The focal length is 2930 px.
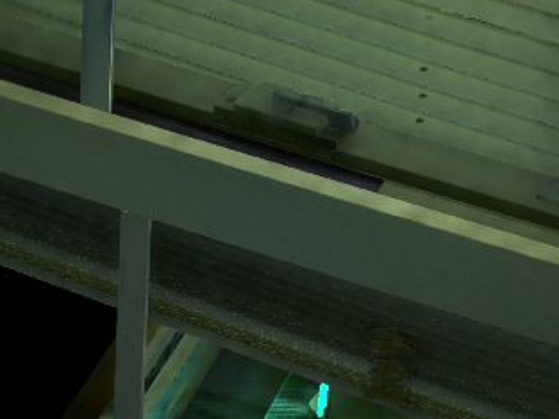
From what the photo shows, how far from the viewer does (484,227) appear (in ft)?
4.227

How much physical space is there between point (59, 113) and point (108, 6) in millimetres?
60

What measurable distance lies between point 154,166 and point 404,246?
0.127 metres

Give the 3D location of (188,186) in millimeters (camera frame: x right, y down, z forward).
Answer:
(-42, -11, 1342)

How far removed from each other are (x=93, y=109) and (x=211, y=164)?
0.224 feet

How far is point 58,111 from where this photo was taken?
4.462 feet

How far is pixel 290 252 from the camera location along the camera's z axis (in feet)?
4.371

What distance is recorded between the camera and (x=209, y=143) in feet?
4.394

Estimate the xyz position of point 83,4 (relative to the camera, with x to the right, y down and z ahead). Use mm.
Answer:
(-90, -94, 1339)

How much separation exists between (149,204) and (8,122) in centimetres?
7.9

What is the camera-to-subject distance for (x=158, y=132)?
4.416 ft

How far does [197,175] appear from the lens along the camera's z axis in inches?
52.64

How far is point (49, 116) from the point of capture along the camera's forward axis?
4.468 feet

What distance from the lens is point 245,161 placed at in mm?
1328

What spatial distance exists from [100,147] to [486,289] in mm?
196

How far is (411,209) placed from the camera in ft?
4.262

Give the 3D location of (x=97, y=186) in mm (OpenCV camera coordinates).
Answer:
(-85, -11, 1367)
